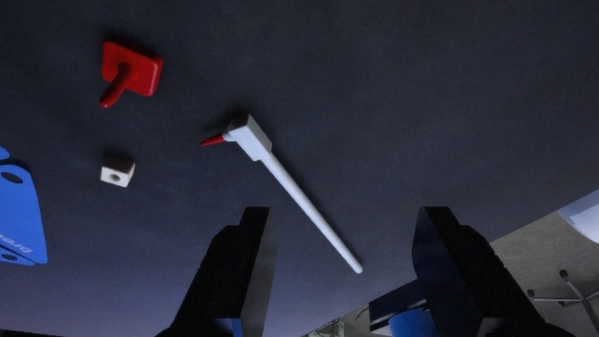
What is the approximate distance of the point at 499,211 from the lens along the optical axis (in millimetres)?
257

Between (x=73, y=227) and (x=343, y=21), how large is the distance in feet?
0.996

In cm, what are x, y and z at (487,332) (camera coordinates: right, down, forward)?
(3.4, 3.0, 5.6)

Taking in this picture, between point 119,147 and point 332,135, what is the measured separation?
5.65 inches

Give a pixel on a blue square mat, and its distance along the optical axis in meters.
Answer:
(20, 224), 0.306 meters

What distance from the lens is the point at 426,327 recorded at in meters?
0.416

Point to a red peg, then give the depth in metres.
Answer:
(119, 66), 0.165 metres

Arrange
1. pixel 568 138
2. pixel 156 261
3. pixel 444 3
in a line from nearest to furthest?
pixel 444 3
pixel 568 138
pixel 156 261

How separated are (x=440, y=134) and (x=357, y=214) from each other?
10.3 cm

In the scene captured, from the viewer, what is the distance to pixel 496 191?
23.7 centimetres

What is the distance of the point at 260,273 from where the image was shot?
74 millimetres

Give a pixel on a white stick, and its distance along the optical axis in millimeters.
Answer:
[245,122], 187 millimeters

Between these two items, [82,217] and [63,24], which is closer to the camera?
[63,24]

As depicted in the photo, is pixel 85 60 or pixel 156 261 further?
pixel 156 261

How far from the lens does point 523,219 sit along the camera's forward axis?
264 millimetres

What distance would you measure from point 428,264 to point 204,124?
162 millimetres

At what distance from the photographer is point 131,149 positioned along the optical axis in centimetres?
22.4

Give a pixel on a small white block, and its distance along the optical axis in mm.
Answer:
[115, 165], 223 mm

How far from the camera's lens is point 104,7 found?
0.153 m

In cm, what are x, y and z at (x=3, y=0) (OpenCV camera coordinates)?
(-13.4, -7.7, 15.4)

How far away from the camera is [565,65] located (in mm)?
157
